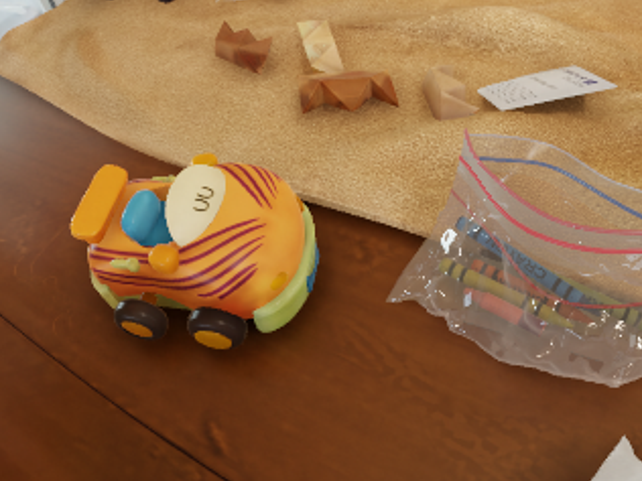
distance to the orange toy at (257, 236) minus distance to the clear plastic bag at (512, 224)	32 mm
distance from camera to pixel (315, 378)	252 mm
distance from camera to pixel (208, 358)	266 mm
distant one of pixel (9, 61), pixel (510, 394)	pixel (9, 61)
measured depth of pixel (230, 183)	255 mm
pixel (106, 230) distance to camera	262 mm
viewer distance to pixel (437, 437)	225 mm
